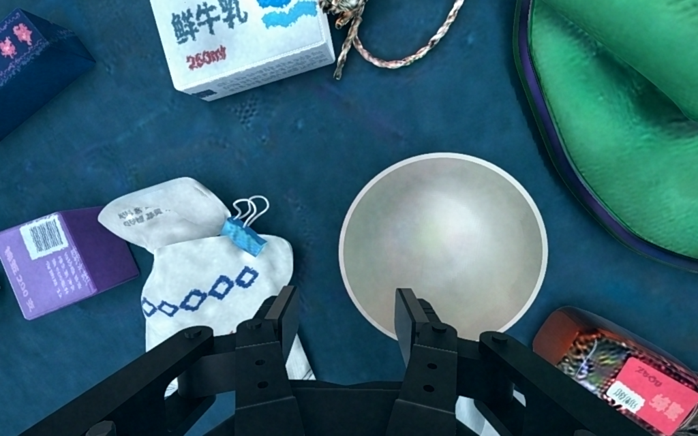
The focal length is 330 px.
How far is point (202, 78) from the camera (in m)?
0.21
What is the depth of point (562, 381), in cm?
8.6
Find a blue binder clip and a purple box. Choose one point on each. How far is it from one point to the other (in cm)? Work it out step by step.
Blue binder clip: at (243, 240), depth: about 22.6 cm
Purple box: at (63, 270), depth: about 24.3 cm
Gap across the image: about 14.1 cm
Depth gap = 24.3 - 22.6 = 1.7 cm
Total distance = sqrt(gap across the image^2 + depth gap^2) = sqrt(14.1^2 + 1.7^2) = 14.2 cm
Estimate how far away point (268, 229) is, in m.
0.27
